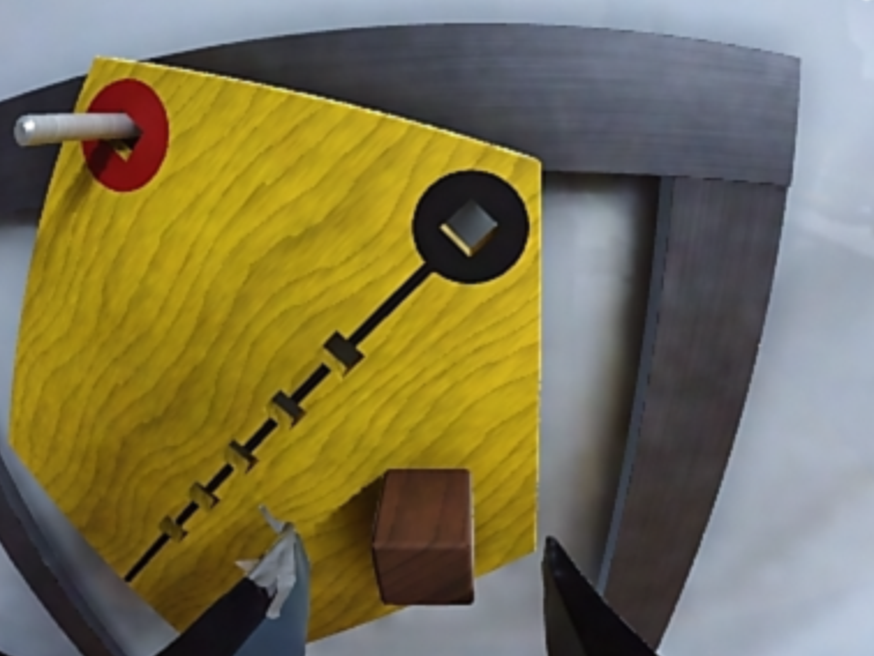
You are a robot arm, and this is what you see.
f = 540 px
Input: Aligning with the yellow pentagonal board located at (225,239). Lateral correction? Vertical correction, in cm? Leave out the unit. Count right and up as positive.
Output: [-3.8, 6.2]
Input: What lateral offset do the fingertips have to make up to be aligned with point (202,112), in cm? Leave out the unit. Use signs: + is right.
Output: -4.0
Input: With respect to the gripper, is point (28,449) located on the left or on the right?
Output: left
Input: Along the gripper's forward direction, how far do the fingertips have left to the yellow pentagonal board located at (225,239), in cm? Leave out the unit.
Output: 2.3
Input: How far is point (146,310) from the fingertips, broken down into sideways, up-down and forward-back, in cm? Leave out the unit. Positive means right and up and forward.
Output: [-6.1, 4.8, 2.3]
Input: how much up/down does the arm need to go, in the gripper's frame, to face point (202,112) straight on
(Unit: cm) Leave out the unit. Positive means up.
Output: 8.8
